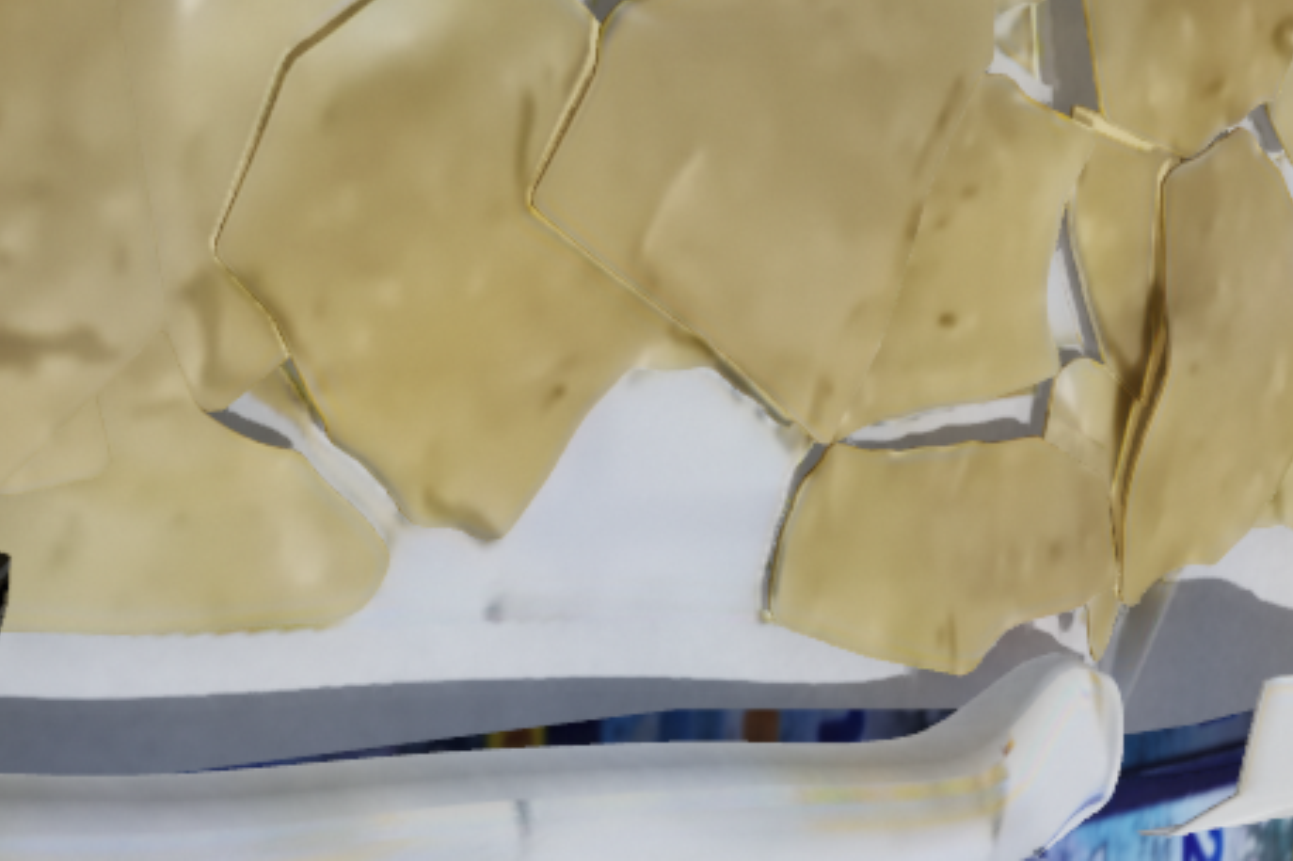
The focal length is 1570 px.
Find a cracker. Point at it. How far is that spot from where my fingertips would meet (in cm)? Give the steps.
Where the fingertips would meet: pixel (25, 227), depth ~ 19.8 cm
Cracker: pixel (1221, 204), depth ~ 34.4 cm
Ahead = object depth - fingertip depth = 34.4 - 19.8 = 14.6 cm
Right of the fingertips ~ 21.2 cm
Down from the fingertips ~ -1.7 cm
Straight-line distance = sqrt(ahead**2 + right**2 + down**2) = sqrt(14.6**2 + 21.2**2 + (-1.7)**2) = 25.8 cm
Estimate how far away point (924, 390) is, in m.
0.304
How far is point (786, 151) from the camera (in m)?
0.269
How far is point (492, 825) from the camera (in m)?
0.229
